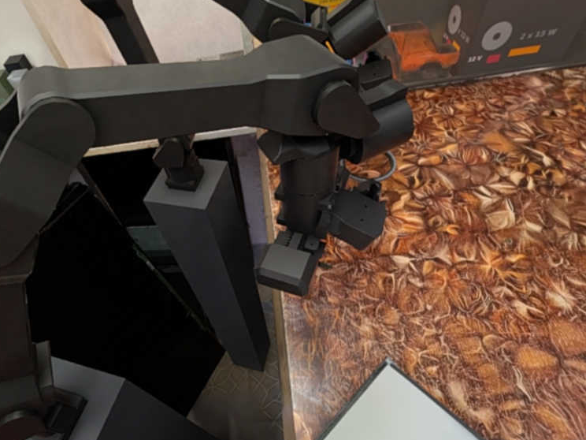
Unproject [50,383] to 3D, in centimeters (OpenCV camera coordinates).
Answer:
(-25.7, 17.4, 33.1)

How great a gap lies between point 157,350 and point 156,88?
124.9 cm

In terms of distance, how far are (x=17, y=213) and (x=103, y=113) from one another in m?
0.076

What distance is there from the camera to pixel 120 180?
3.952 ft

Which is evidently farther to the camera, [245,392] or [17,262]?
[245,392]

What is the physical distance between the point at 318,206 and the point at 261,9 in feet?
0.889

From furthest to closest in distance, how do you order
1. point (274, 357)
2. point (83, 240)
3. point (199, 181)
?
1. point (274, 357)
2. point (83, 240)
3. point (199, 181)

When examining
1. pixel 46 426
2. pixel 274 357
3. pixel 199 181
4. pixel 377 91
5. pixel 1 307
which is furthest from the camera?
pixel 274 357

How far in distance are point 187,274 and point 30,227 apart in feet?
2.455

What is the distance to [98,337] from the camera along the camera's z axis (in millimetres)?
1009

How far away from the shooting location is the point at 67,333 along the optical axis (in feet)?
3.022

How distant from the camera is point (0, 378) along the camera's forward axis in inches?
11.68

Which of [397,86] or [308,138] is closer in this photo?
[308,138]

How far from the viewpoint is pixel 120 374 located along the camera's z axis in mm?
1100

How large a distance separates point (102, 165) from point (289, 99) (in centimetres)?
110.9

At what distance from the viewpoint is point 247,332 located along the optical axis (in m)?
1.163

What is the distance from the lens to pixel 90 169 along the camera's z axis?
1148 mm

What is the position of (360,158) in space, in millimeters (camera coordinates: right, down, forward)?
(63, -58, 347)

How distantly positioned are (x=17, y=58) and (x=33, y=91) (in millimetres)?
1024

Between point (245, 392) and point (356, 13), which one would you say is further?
point (245, 392)

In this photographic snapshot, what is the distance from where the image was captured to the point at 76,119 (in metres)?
0.188

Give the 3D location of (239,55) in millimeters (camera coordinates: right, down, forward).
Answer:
(-144, -425, 924)

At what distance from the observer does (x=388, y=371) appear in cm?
41.7
